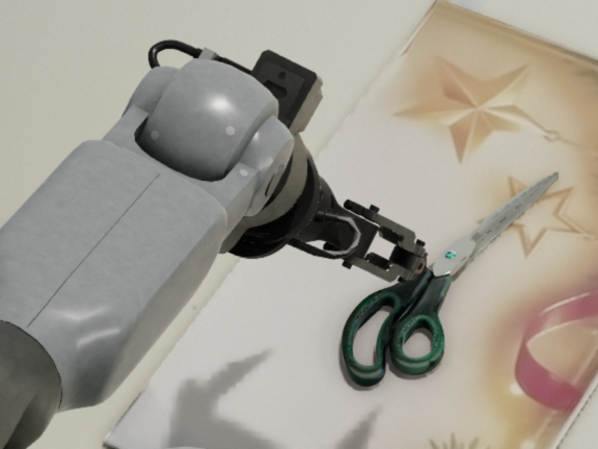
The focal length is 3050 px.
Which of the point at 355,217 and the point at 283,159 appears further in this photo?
the point at 355,217

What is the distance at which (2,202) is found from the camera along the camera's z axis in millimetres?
2298

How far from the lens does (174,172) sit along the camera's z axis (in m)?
1.761

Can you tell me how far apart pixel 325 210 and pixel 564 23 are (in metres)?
0.519

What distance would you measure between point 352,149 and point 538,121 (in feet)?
0.469

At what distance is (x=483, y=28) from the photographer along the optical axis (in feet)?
7.812

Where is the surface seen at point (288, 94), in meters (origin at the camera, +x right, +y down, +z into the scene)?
(-0.007, -0.079, 1.862)

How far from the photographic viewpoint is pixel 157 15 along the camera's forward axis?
241.8cm

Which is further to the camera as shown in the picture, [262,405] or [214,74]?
[262,405]

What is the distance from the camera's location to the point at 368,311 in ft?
7.199

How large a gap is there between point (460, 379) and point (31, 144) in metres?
0.402

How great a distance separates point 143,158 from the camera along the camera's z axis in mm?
1743

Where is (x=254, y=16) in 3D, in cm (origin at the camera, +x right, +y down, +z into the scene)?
(-3.5, -16.4, 241.1)

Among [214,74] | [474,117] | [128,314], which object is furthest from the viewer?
[474,117]

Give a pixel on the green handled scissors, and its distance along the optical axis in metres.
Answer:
(411,308), 2.187 metres

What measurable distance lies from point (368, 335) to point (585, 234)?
18.3cm

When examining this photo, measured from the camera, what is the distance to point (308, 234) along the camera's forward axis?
6.370ft

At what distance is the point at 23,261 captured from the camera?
1647 millimetres
